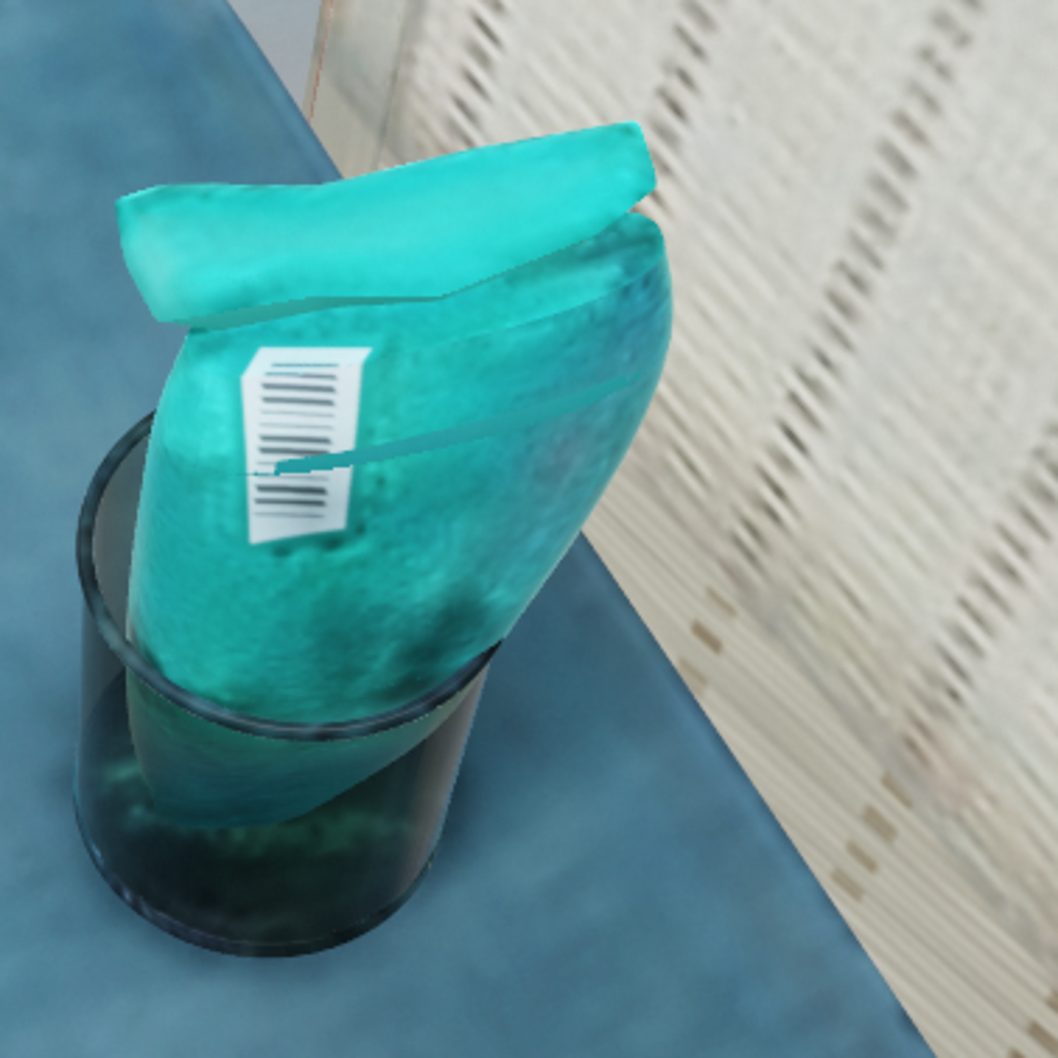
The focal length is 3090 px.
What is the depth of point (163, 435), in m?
0.55
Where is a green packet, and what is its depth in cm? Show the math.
Pixel: (499, 379)
Endpoints: (145, 468), (651, 398)
Size in pixels = √((651 - 145)² + (468 - 398)²) = 511 px
Real size ≈ 9.5 cm
Depth = focal length × real size / size in pixels = 3090 × 9.5 / 511 = 57.4 cm
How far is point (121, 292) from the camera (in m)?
0.77
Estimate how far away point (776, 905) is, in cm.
67.2
